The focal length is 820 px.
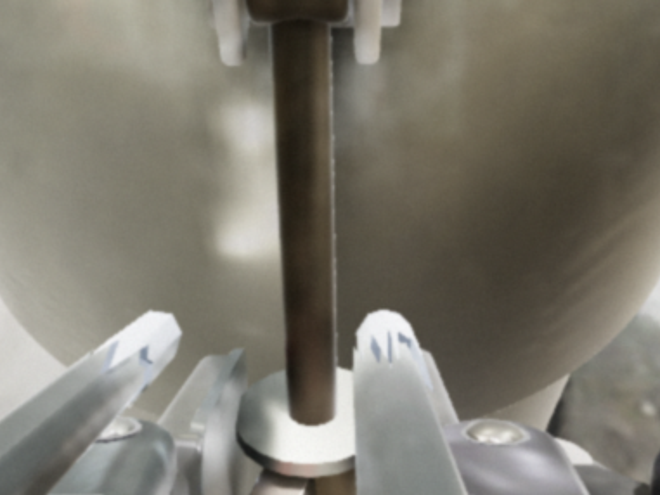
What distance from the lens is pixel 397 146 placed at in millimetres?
114

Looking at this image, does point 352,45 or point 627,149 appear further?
point 627,149

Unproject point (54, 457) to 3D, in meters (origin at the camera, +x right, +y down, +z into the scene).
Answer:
(-0.008, 0.006, 0.025)

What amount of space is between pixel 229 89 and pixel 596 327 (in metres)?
0.117

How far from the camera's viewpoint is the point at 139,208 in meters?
0.128

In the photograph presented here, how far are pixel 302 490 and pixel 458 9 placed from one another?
60 mm

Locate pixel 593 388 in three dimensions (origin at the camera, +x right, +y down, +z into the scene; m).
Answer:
(0.153, 0.082, 0.471)

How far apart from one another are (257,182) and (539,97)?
0.042 meters

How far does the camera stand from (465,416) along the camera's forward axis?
0.189m

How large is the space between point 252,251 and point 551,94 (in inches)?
2.06

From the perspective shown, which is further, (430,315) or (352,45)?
(430,315)

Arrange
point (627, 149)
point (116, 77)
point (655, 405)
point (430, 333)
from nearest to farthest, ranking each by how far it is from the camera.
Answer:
point (116, 77)
point (627, 149)
point (430, 333)
point (655, 405)

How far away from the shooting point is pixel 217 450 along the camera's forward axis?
3.39 inches

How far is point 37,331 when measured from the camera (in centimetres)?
19.7

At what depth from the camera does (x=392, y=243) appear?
131mm

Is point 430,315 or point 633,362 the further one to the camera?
point 633,362

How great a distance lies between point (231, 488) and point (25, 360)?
43.0 cm

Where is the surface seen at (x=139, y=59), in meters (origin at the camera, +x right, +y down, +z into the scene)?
(-0.024, -0.024, 0.103)

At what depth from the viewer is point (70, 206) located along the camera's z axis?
13.5 centimetres

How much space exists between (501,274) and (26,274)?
95mm

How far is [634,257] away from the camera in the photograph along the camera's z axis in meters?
0.168

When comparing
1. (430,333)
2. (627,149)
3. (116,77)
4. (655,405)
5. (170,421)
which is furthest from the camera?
(655,405)

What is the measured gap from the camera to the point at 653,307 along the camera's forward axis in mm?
504
